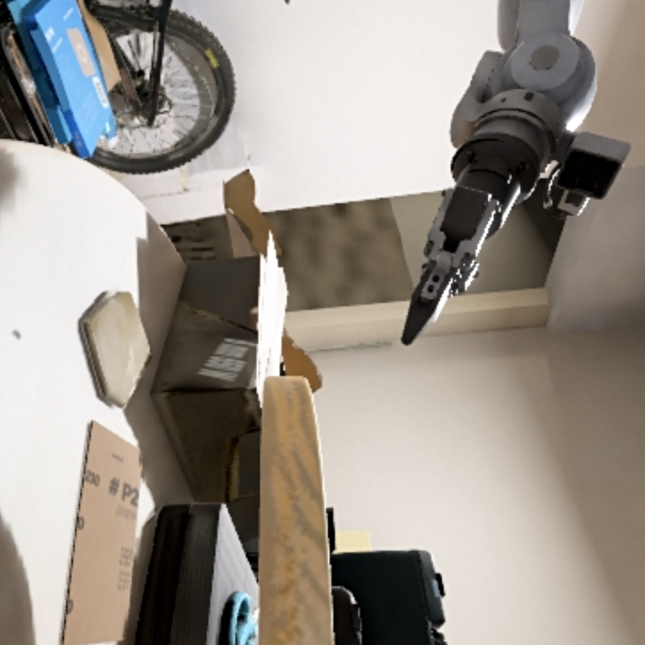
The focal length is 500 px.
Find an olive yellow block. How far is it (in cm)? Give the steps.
Pixel: (116, 325)
Edges: (103, 297), (131, 392)
Size in the image = √((131 - 103)² + (392 - 297)²) = 99 px
Physical size ≈ 7.3 cm
Distance from the camera = focal length × physical size / size in the image = 500 × 7.3 / 99 = 36.9 cm
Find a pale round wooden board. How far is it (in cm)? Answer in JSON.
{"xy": [289, 628], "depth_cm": 12.8}
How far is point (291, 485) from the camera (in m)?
0.150
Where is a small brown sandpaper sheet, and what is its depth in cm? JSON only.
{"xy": [116, 481], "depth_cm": 34.8}
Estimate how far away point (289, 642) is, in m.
0.127
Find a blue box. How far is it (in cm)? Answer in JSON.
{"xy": [63, 61], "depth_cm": 114.0}
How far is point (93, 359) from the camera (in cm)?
32.7
